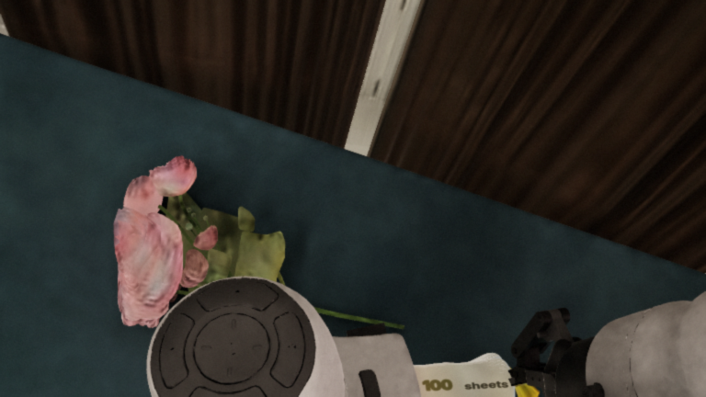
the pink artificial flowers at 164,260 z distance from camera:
26 inches
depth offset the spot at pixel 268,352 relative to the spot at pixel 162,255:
-12 inches
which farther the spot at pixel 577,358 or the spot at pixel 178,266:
The spot at pixel 178,266
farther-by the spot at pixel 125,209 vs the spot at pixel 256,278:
13 inches
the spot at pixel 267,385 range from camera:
13 inches
